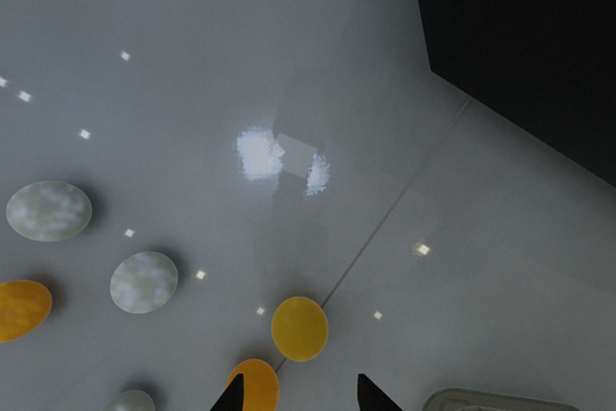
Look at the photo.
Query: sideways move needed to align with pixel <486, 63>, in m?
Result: Right: 0.085 metres.
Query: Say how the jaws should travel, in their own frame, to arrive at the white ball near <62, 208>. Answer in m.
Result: Left: 0.147 metres, up: 0.085 metres and forward: 0.037 metres.
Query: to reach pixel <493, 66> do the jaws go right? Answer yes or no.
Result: Yes.
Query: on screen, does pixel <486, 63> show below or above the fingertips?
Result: Above.
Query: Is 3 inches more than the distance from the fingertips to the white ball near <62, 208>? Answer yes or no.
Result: No.
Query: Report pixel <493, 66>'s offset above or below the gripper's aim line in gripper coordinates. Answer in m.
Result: Up: 0.156 metres.
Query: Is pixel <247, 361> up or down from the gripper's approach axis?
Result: Down.
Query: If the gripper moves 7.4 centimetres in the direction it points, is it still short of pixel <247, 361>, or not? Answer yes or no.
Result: No.
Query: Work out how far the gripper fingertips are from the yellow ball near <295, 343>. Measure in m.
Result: 0.028 metres.
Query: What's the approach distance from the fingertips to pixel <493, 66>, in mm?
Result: 7 millimetres.
